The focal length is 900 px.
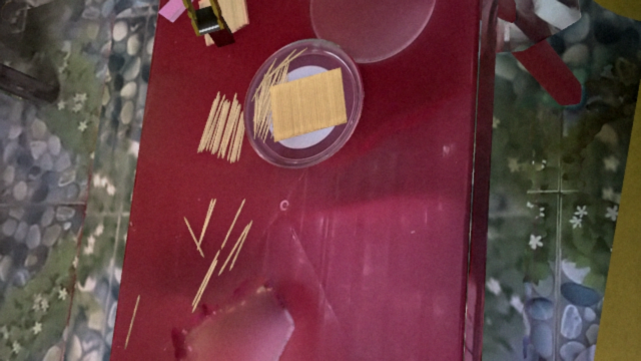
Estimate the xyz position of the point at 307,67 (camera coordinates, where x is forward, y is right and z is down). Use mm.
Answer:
(995, -14, -125)

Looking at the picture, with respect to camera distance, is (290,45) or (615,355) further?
(290,45)

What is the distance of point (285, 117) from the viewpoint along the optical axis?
0.986 m

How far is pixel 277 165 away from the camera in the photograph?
974mm

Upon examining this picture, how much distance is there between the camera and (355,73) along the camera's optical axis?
96.3 centimetres

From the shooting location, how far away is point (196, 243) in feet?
3.288

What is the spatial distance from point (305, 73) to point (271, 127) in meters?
0.071

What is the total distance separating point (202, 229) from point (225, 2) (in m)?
0.273

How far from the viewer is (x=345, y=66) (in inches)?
38.31

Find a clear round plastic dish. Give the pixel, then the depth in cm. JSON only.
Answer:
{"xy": [315, 147], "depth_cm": 96.5}

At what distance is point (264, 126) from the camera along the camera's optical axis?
999 millimetres

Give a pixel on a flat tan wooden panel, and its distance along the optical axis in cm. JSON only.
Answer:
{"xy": [317, 109], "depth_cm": 97.1}

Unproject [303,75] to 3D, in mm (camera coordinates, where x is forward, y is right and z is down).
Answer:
(995, -18, -116)

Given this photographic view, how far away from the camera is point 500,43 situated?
1032mm

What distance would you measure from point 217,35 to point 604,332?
818 millimetres

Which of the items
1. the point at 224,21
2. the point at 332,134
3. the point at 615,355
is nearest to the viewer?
the point at 615,355

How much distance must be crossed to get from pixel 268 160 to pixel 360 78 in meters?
0.134

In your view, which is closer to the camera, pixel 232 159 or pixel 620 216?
pixel 620 216

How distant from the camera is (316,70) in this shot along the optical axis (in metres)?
0.989
